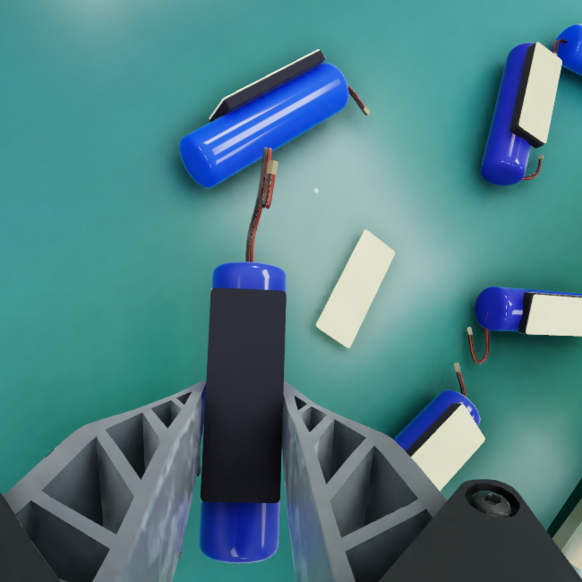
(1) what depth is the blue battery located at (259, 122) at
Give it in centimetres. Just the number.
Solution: 16.7
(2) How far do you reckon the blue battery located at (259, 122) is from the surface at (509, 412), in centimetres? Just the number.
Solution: 15.3
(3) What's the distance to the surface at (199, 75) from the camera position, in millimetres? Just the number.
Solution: 181
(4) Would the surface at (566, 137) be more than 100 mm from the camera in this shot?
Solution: yes
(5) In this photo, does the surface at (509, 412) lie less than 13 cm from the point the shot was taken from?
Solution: no
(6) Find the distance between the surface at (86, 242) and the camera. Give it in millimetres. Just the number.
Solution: 156
